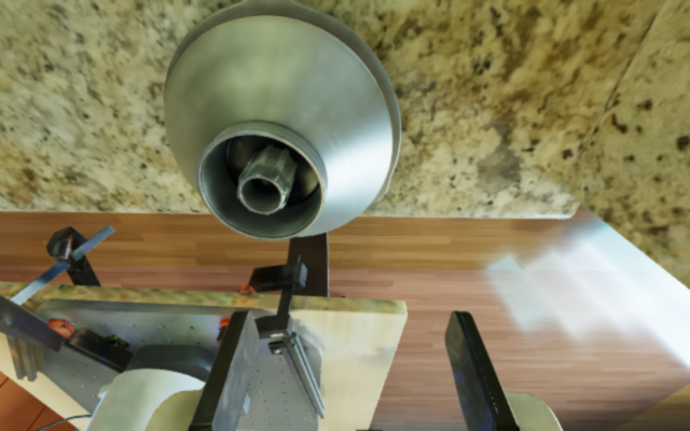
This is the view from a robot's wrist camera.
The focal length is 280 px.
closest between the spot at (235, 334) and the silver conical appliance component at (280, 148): The spot at (235, 334)
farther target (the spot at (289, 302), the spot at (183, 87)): The spot at (289, 302)
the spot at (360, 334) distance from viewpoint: 43 centimeters
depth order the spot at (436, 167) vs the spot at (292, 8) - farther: The spot at (436, 167)
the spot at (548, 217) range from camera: 24 centimeters
